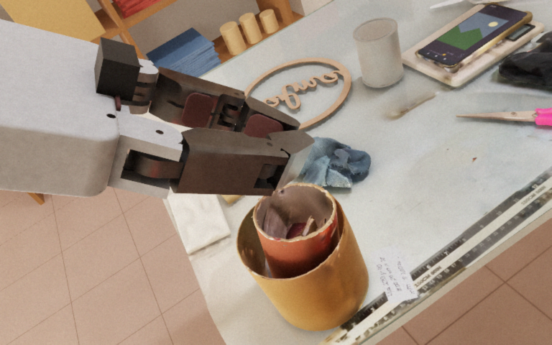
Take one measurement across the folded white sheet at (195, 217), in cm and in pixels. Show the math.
True size ≈ 6.7 cm
Edge pixels: (176, 225), (221, 208)
Size in pixels = √((221 − 176)² + (225 − 208)²) = 48 px
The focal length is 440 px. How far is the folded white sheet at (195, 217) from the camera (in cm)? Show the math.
Depth = focal length × true size / size in pixels = 440 × 6.7 / 48 = 61.4 cm
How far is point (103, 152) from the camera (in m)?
0.235
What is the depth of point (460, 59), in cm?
63.9
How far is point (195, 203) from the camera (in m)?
0.622
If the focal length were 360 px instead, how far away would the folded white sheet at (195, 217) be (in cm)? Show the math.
Depth = focal length × true size / size in pixels = 360 × 6.7 / 48 = 50.2 cm
